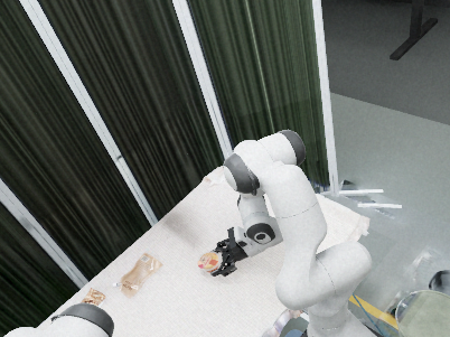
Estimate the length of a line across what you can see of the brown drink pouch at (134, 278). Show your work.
Real size ≈ 18.5 cm
Opposite edges: (122, 293), (154, 257)
Apparent size = √((154 − 122)² + (293 − 257)²) = 48 px
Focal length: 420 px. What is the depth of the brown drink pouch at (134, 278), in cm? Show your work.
Distance = focal length × real size ÷ apparent size = 420 × 18.5 ÷ 48 = 161.9 cm
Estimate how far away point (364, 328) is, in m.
1.206
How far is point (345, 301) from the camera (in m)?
1.081
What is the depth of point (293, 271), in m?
1.011
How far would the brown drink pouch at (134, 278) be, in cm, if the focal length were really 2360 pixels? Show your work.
Distance = focal length × real size ÷ apparent size = 2360 × 18.5 ÷ 48 = 909.6 cm
